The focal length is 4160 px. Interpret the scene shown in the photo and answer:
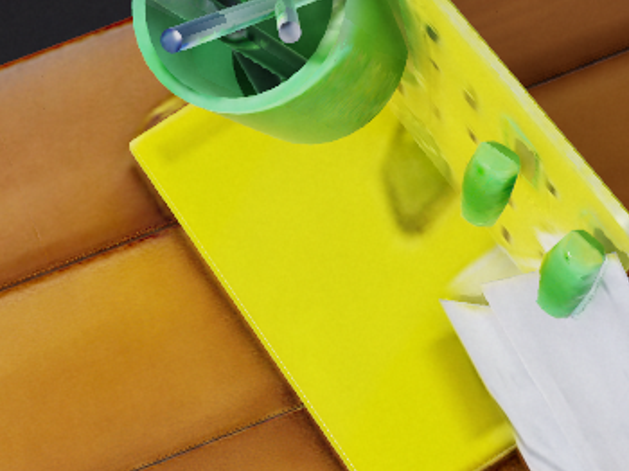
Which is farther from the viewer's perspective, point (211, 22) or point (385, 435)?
point (385, 435)

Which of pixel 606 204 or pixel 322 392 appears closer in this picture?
pixel 606 204

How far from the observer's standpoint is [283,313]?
1.446 metres

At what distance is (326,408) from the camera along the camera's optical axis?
4.714 feet

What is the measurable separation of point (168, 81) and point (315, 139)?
72mm

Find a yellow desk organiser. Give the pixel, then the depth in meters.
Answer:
(369, 247), 1.452 meters

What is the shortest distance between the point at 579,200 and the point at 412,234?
151mm

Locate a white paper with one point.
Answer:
(590, 407)

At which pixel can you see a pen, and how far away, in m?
(241, 13), 1.309 m

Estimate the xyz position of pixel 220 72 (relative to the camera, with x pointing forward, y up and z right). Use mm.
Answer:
(1383, 54, -31)

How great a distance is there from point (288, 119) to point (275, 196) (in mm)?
121

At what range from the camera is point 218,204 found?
4.779 feet

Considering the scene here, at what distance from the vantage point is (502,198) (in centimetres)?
132.2

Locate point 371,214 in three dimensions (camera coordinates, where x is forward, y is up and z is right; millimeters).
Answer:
(1455, 7, 20)

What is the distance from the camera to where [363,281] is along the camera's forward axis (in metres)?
1.449

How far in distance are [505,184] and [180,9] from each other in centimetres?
11.8

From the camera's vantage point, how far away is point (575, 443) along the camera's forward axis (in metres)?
1.381

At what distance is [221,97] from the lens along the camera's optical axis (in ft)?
4.326

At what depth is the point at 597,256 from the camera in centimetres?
130.2
